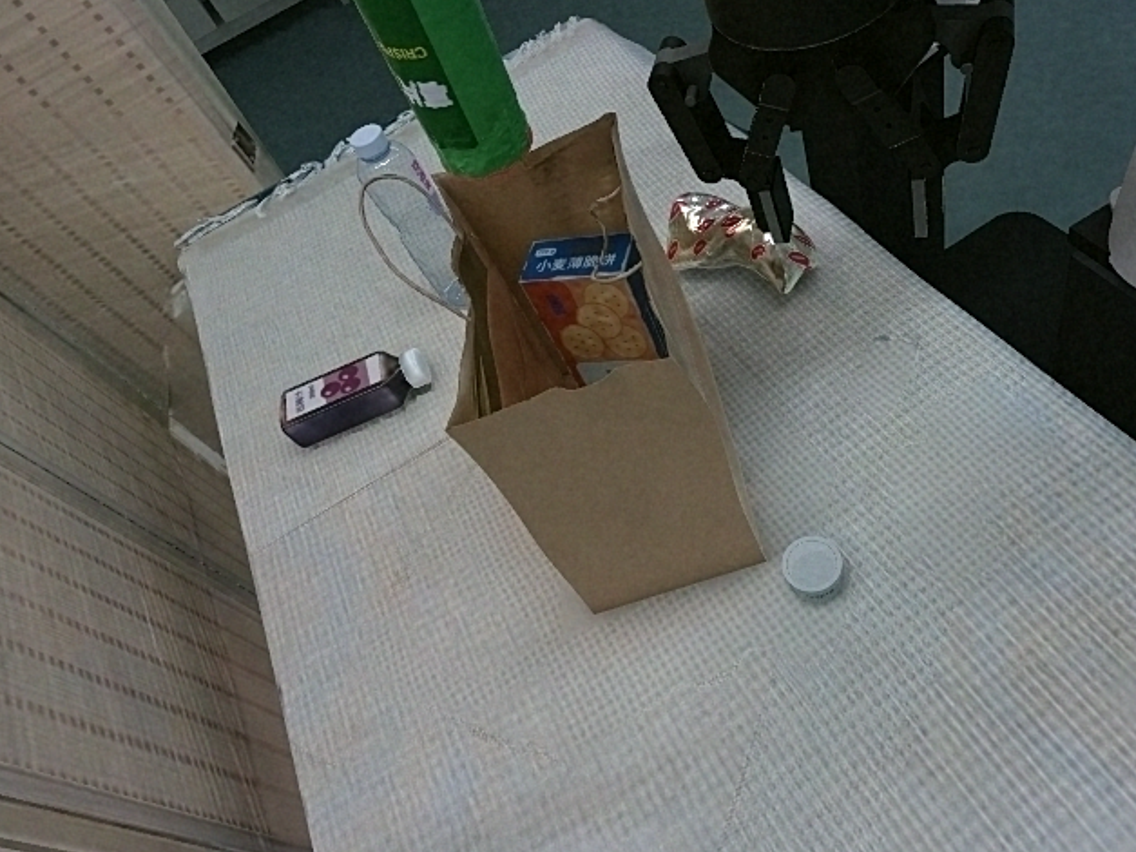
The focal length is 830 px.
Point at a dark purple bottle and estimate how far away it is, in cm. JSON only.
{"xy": [321, 414], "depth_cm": 87.9}
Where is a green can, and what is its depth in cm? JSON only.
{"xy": [437, 49], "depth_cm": 48.5}
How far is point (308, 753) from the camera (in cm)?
69.9
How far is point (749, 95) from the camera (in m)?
0.326
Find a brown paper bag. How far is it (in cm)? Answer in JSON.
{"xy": [625, 470], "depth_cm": 56.0}
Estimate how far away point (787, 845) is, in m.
0.565
